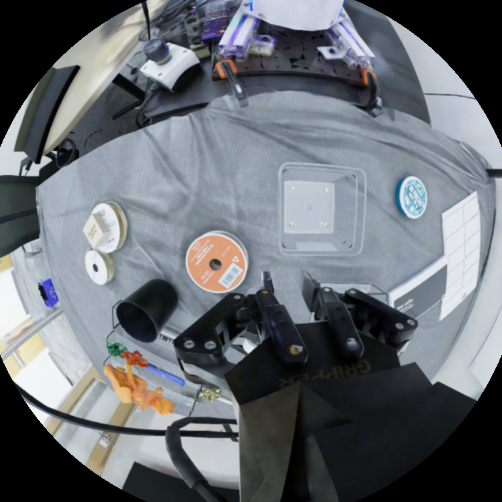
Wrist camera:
1. Determine whether the orange ribbon spool at [202, 266] or the emergency stop box at [176, 73] is closer to the gripper's fingertip. Reply in plain English.
The orange ribbon spool.
2. Is the ribbon spool at [117, 216] on the gripper's right or left side? Reply in plain English.
Left for the ribbon spool at [117, 216].
3. Which is closer to the end-of-arm tool, the orange cloth at [123, 389] or the black mug at [144, 302]? Reply in plain English.
The black mug sits closer.
4. Report fingertip-to-point at [395, 127] range. Reply in plain English.
The fingertips are 341 mm from the point at [395, 127].
5. Distance and direction, both horizontal and vertical, from the gripper's aim to the clear container at [319, 225]? Reply in plain English.
Go 68 mm to the right and 35 mm up.
